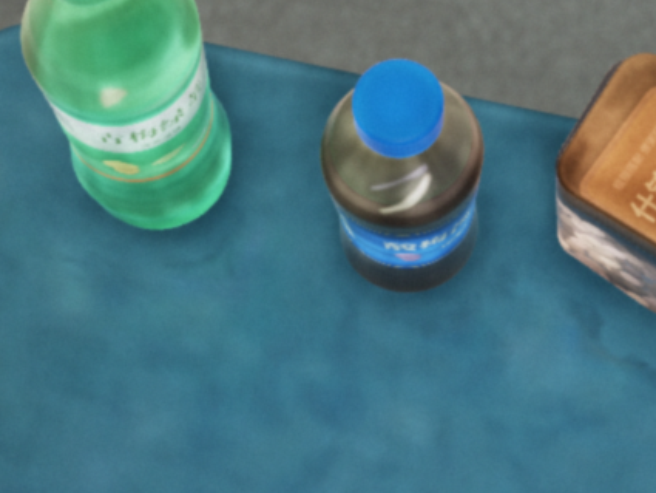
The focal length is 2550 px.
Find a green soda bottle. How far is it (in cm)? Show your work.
Position in the image: (131, 59)
Edges: (58, 118), (206, 68)
Size in the image = √((206 − 58)² + (118 − 68)²) = 156 px
True size ≈ 5.5 cm
Depth = focal length × true size / size in the image = 2550 × 5.5 / 156 = 89.9 cm
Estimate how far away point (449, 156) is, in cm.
89.4
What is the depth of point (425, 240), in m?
0.929
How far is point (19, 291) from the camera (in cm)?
100.0
